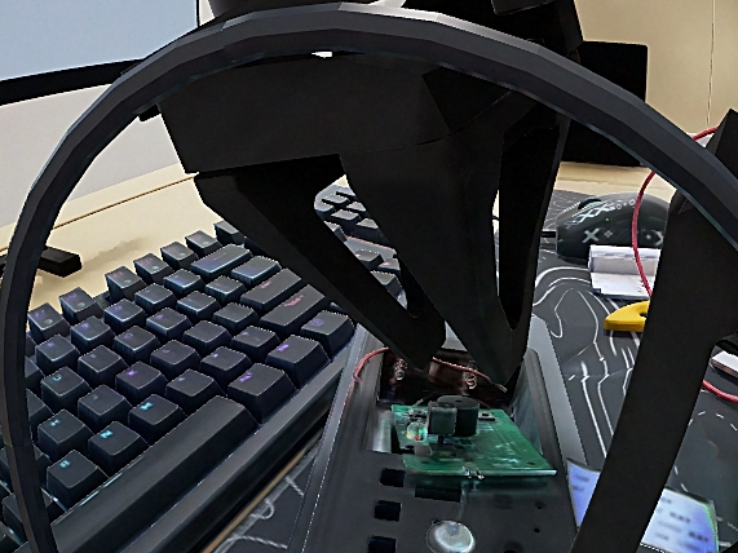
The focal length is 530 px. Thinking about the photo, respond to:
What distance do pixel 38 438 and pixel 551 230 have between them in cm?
33.4

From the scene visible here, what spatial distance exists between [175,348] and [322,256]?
4.62 inches

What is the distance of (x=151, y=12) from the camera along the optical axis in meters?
0.360

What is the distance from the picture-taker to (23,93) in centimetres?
28.3

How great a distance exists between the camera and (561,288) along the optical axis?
30.5 cm

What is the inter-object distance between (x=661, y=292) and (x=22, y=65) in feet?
1.192

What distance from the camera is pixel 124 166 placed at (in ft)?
4.010

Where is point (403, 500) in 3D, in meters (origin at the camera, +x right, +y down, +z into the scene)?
(0.007, 0.049, 0.109)

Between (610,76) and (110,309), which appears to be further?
(610,76)

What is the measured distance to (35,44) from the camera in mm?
278

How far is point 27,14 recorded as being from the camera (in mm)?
266

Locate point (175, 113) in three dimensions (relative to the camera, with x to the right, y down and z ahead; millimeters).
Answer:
(-41, -33, 102)

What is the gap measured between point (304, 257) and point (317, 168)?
0.020 metres

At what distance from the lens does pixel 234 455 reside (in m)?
0.170

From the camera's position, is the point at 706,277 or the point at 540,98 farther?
the point at 706,277

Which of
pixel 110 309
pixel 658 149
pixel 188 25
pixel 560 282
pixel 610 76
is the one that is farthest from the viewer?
pixel 610 76

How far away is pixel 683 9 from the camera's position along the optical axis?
4.610 feet
